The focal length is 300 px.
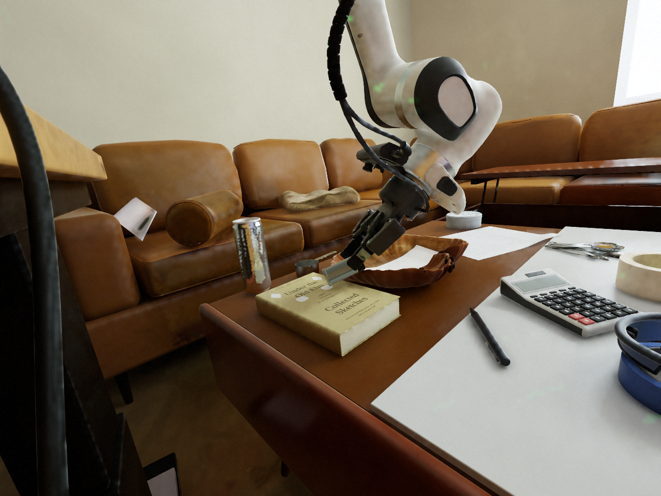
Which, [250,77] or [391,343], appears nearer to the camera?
[391,343]

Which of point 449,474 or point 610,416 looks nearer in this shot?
point 449,474

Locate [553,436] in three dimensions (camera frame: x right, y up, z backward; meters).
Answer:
(0.181, -0.152, -0.243)

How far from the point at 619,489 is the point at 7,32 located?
2190 mm

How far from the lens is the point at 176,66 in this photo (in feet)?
5.66

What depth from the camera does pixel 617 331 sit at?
29.7 centimetres

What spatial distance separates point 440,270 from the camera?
52.3cm

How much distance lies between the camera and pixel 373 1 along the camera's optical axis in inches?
16.63

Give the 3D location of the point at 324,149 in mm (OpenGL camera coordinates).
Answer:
(-41, 679, -2061)

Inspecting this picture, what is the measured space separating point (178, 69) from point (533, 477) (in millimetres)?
2186

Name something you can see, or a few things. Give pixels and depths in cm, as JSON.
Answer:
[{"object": "sofa bolster cushion", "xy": [204, 222], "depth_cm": 98.5}, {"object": "grey calculator", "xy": [588, 320], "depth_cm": 36.6}, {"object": "silver can", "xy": [246, 244], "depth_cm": 57.8}, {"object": "pale yellow book", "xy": [341, 315], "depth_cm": 42.2}]

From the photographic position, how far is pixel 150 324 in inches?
37.78

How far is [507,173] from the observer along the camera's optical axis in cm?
111.4

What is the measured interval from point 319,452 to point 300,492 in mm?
439

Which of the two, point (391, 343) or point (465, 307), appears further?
point (465, 307)

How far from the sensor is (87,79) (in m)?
1.47

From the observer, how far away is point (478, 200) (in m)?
1.96

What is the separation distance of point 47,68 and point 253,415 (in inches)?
71.99
